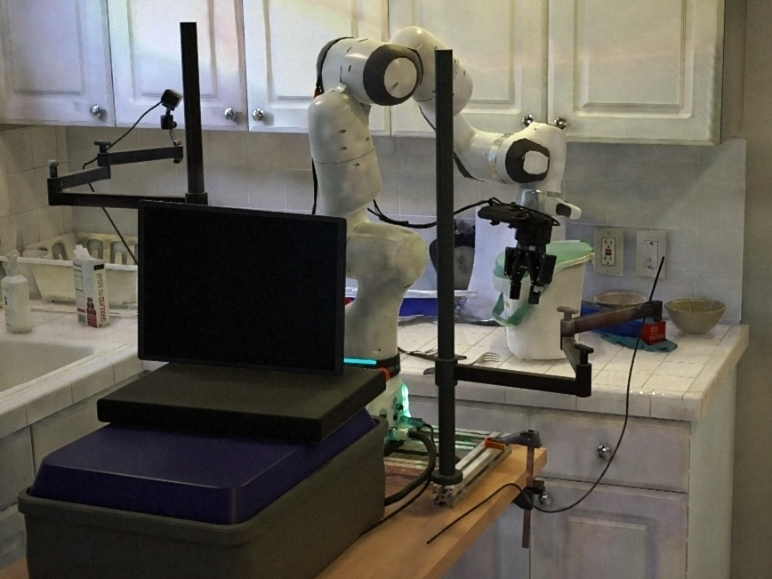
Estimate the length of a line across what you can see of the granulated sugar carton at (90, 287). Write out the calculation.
Real span ≈ 19.5 cm
Opposite edges: (87, 250), (94, 327)
Span in pixels = sqrt((94 - 87)^2 + (327 - 250)^2) = 77 px
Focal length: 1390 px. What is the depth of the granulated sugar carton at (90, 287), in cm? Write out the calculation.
Distance from the camera = focal length * real span / span in pixels = 1390 * 19.5 / 77 = 352.0 cm
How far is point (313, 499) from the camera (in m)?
2.032
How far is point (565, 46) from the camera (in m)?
3.056
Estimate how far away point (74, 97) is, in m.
3.544
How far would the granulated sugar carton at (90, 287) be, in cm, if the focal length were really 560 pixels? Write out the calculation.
Distance from the camera = focal length * real span / span in pixels = 560 * 19.5 / 77 = 141.8 cm
